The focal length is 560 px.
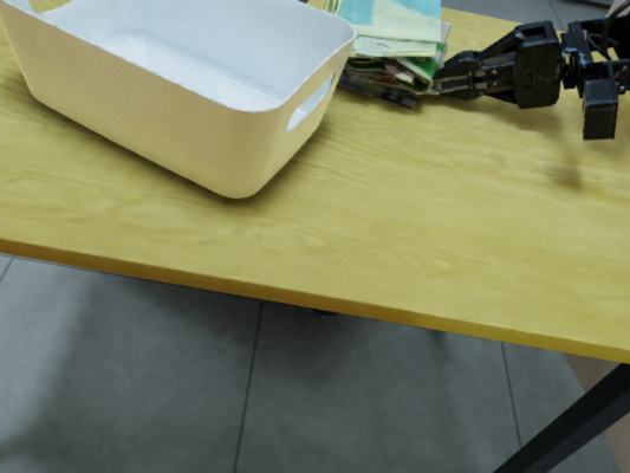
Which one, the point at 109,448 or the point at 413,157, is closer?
the point at 413,157

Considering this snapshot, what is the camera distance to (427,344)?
4.473 feet

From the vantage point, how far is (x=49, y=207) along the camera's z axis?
1.574ft

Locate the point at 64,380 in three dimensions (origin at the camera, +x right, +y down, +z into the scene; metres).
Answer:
(-0.514, 0.295, 1.135)

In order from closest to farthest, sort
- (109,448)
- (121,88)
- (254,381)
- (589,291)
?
1. (121,88)
2. (589,291)
3. (109,448)
4. (254,381)

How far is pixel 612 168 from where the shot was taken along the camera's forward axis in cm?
67.5

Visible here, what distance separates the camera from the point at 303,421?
117.5 cm

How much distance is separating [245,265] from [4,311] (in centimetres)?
97.3

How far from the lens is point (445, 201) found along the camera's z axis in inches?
22.86

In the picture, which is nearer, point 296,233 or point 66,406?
point 296,233

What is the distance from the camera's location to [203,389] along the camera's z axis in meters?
1.179

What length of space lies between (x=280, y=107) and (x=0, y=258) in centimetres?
112.8

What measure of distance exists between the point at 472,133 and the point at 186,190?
13.78 inches

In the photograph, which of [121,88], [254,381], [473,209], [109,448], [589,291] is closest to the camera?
[121,88]

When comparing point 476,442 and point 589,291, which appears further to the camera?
point 476,442

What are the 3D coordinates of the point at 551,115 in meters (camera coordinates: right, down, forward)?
(0.302, -0.155, 0.731)

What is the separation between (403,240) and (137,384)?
2.725 ft

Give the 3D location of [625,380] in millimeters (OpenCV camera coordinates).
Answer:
(340, 157, 630)

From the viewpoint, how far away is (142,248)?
46.9 cm

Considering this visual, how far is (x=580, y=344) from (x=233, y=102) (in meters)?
0.423

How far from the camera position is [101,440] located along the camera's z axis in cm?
107.0

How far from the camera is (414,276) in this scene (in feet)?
1.657

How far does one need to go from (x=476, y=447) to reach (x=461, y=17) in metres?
0.863
